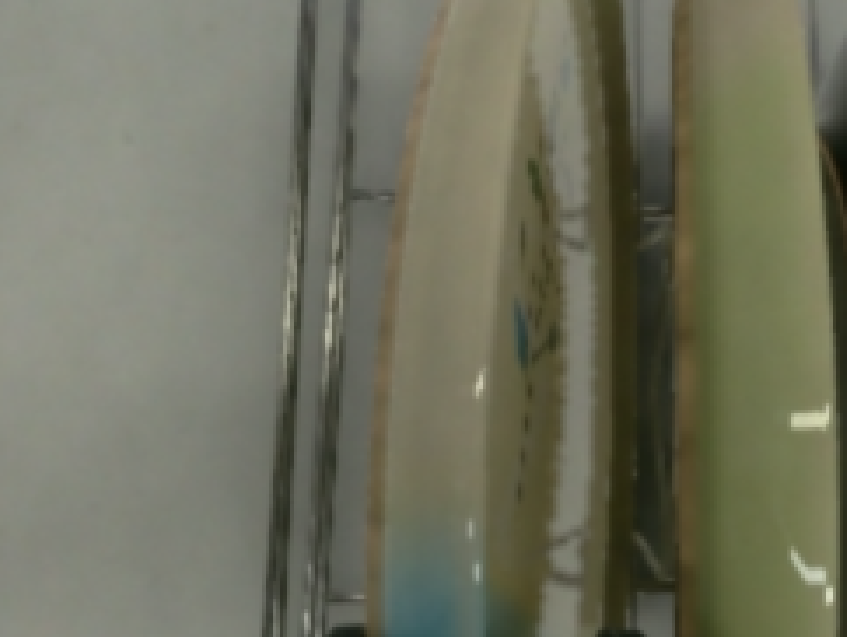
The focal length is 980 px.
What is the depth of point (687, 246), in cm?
11.8
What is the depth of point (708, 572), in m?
0.106
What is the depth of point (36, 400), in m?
0.276
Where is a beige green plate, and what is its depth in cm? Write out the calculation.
Position in the image: (775, 278)
Edges: (672, 318), (832, 318)
Size in the image = 832 − 672 = 160 px
True size ≈ 1.9 cm
Distance from the camera = focal length × true size / size in the image = 980 × 1.9 / 160 = 11.6 cm
